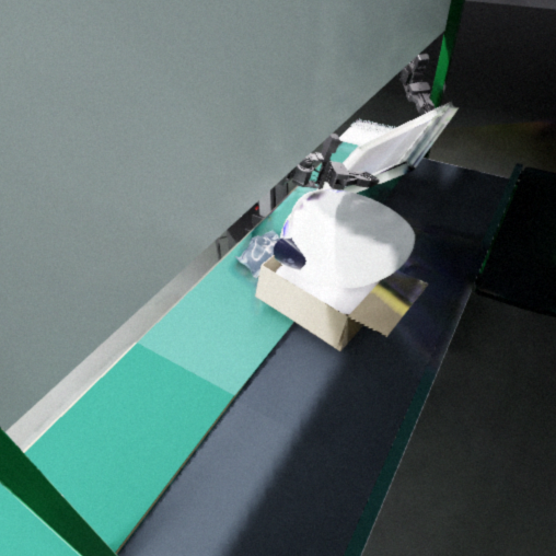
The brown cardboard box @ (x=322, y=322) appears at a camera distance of 122.6cm.
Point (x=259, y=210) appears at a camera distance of 227.7cm.
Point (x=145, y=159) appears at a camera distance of 63.8cm.
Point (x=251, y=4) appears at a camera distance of 72.2cm.
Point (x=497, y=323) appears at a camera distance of 224.4cm.
